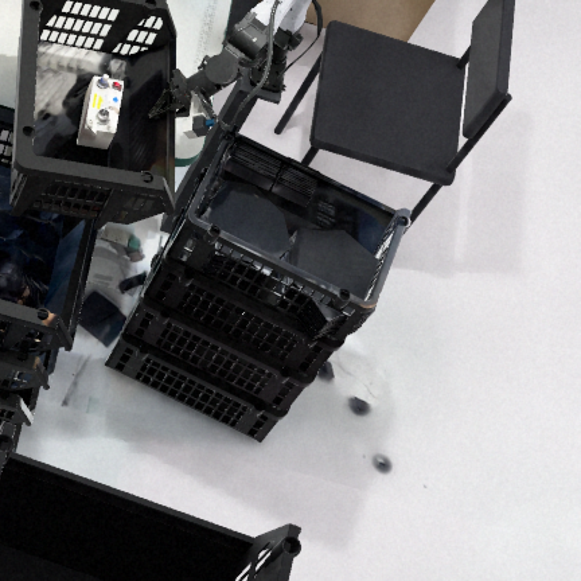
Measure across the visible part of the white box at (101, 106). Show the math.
Physical size ≈ 14.8 cm
Edge pixels: (94, 147), (107, 75)
Apparent size = √((107 − 94)² + (147 − 75)²) = 73 px
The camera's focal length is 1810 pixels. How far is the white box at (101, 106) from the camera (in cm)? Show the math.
Depth = focal length × physical size / apparent size = 1810 × 14.8 / 73 = 367.0 cm
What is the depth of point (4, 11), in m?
3.926
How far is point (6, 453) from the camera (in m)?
2.762
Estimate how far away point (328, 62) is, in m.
4.442
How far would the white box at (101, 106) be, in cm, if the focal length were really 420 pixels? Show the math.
Depth = focal length × physical size / apparent size = 420 × 14.8 / 73 = 85.2 cm
